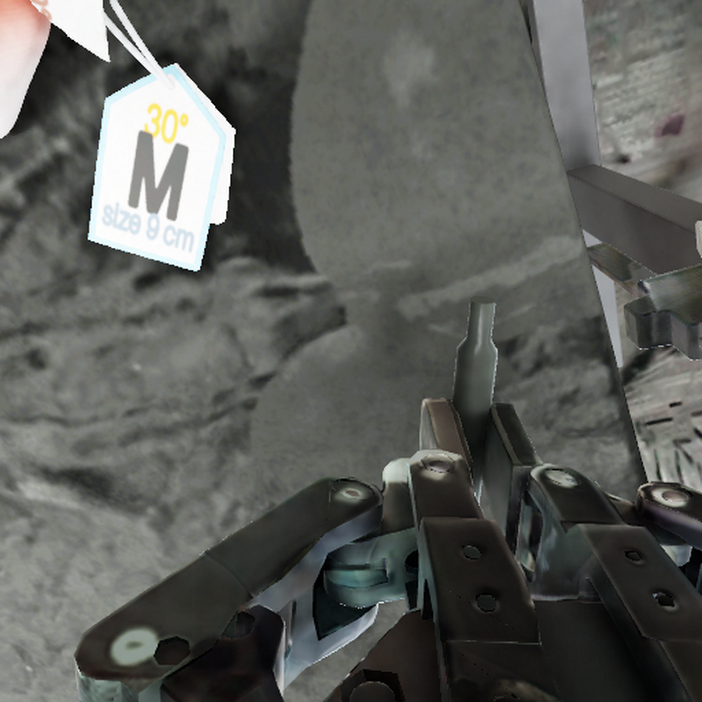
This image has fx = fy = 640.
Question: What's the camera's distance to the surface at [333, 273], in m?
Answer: 0.188

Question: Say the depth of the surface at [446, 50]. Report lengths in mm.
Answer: 164

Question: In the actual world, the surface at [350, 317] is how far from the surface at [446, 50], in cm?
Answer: 7.7

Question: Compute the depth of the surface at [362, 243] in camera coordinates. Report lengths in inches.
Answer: 7.2

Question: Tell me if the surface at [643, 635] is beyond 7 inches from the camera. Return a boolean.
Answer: False

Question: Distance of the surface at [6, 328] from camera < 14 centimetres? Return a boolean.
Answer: False

